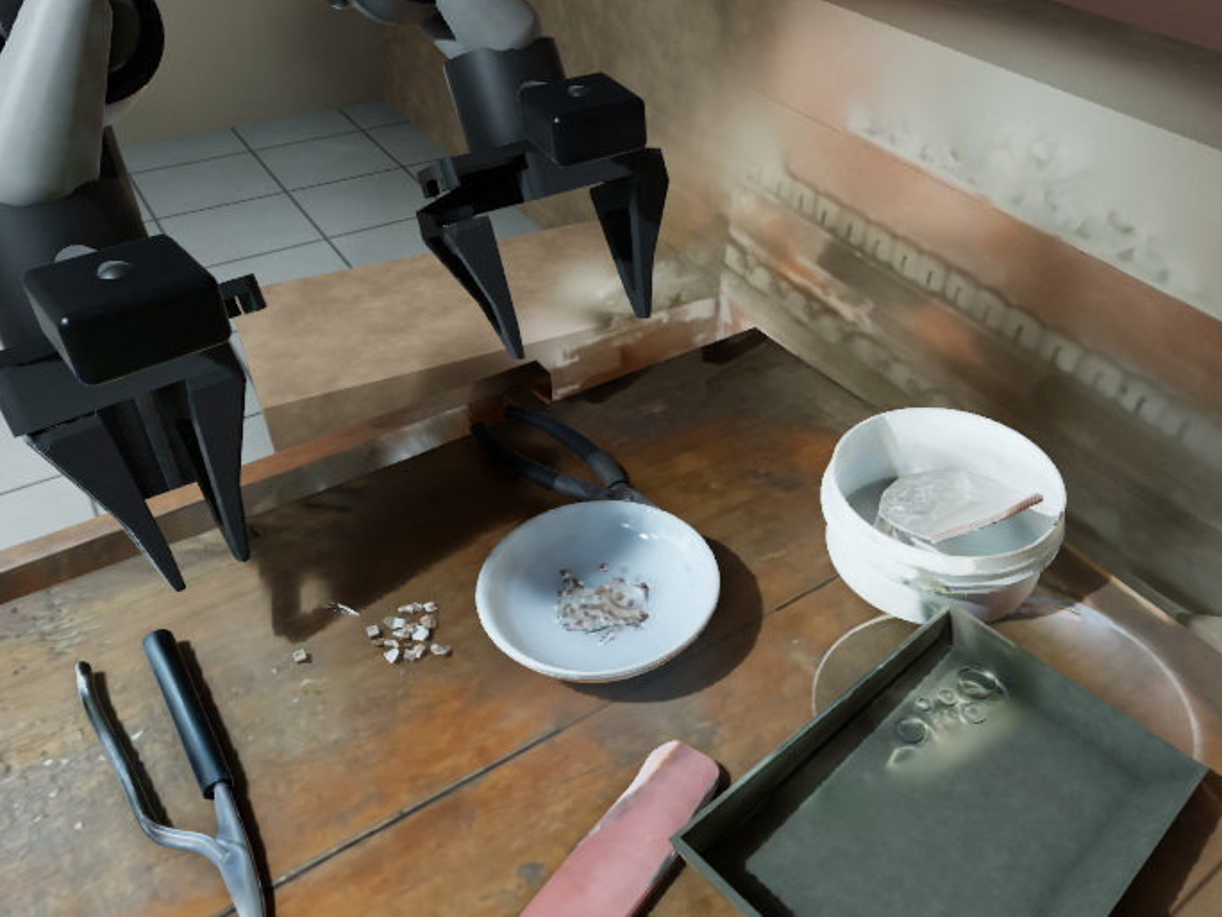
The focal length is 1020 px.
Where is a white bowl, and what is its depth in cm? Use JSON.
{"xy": [669, 562], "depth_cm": 45.4}
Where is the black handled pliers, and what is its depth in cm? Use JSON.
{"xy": [510, 456], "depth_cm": 51.9}
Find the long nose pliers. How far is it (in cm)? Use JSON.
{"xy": [245, 896], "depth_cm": 33.5}
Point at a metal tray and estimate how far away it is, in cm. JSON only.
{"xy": [931, 785], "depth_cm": 38.3}
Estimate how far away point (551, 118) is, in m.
0.411
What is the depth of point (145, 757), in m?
0.381
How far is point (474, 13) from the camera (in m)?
0.465
